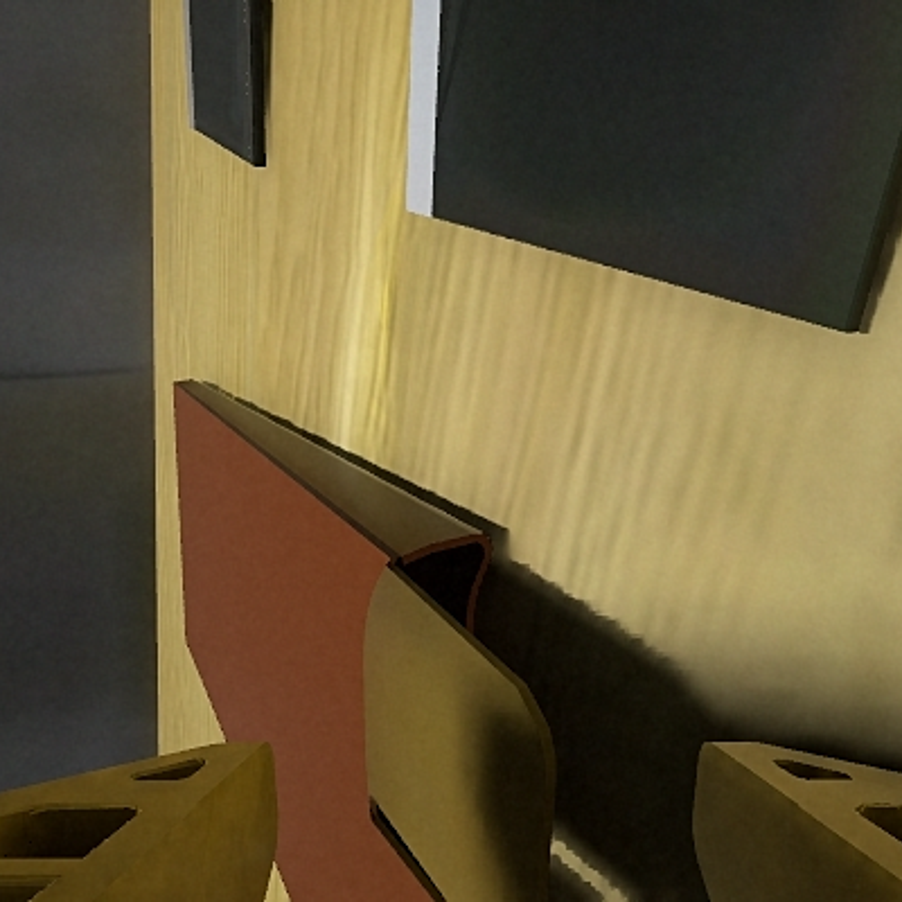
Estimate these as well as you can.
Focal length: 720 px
Lateral offset direction of the black cleaver at pixel (226, 113) relative to the TCP: left or right? Tell me briefly.
Looks like left.
Fingertips to the point at (204, 704): how far, in inches? Tell me briefly.
Estimated at 12.2 in.
Compute the lateral displacement of the point at (206, 706) from the center of the fingertips. I need it in inches. Tell me briefly.
Something like 4.9 in to the left.
How far away from the fingertips is the point at (447, 68), in inches? Tell me briefly.
Around 4.4 in, I'd say.
Estimate how much forward motion is left before the fingertips draw level with the black cleaver at pixel (226, 113). I need it in inches. Tell me briefly.
Close to 6.8 in.
How much further along its pointing direction must the tool tip go to reach the level of the point at (206, 706), in inches? Tell me briefly.
About 9.3 in.
